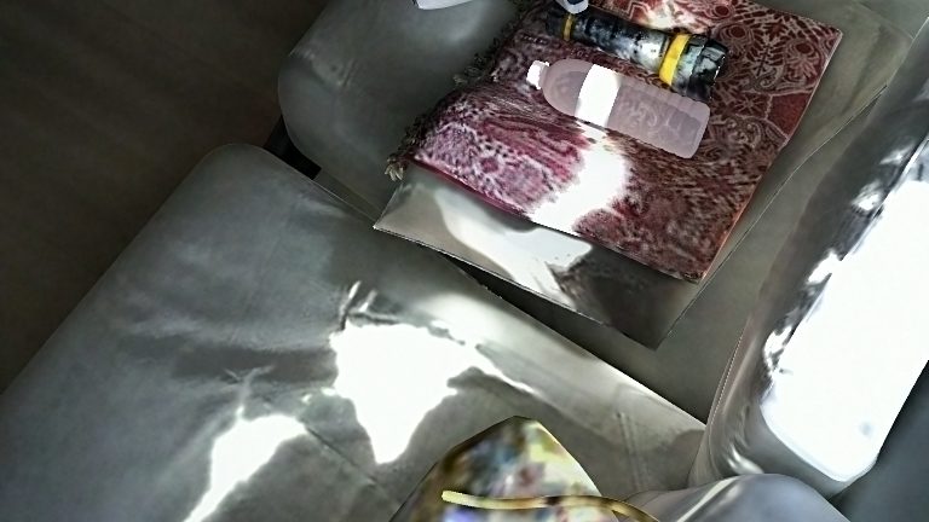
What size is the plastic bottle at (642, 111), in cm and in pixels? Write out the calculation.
True size ≈ 18.7 cm
Edges: (540, 74), (703, 134)
Apparent size = √((703 − 540)² + (134 − 74)²) = 174 px
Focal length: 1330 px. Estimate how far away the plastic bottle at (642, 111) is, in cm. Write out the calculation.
Distance = focal length × true size ÷ apparent size = 1330 × 18.7 ÷ 174 = 142.9 cm
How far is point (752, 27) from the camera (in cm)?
146.3
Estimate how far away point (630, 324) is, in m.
1.337
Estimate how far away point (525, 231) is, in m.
1.350
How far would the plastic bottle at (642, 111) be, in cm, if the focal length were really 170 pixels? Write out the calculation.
Distance = focal length × true size ÷ apparent size = 170 × 18.7 ÷ 174 = 18.3 cm
